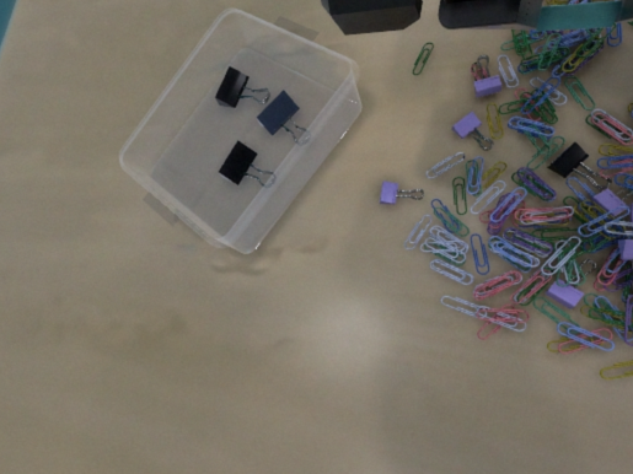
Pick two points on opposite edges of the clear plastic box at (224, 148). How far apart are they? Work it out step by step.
Real size ≈ 18.9 cm
Edge pixels: (168, 222), (315, 30)
Size in the image = sqrt((315 - 168)^2 + (222 - 30)^2) = 242 px
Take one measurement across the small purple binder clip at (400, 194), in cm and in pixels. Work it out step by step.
Real size ≈ 3.0 cm
Edge pixels: (381, 192), (422, 198)
Size in the image = sqrt((422 - 381)^2 + (198 - 192)^2) = 41 px
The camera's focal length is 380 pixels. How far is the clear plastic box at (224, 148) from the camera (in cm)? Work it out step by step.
Distance from the camera = focal length * real size / size in the image = 380 * 18.9 / 242 = 29.7 cm
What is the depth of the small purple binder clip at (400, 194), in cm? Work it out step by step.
Distance from the camera = focal length * real size / size in the image = 380 * 3.0 / 41 = 27.8 cm
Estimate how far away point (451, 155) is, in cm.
27.6
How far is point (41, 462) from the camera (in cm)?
35.0
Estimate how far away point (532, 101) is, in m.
0.26
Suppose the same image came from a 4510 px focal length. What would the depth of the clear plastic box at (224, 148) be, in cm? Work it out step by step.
Distance from the camera = focal length * real size / size in the image = 4510 * 18.9 / 242 = 352.2 cm
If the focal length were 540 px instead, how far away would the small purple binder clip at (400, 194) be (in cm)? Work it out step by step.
Distance from the camera = focal length * real size / size in the image = 540 * 3.0 / 41 = 39.5 cm
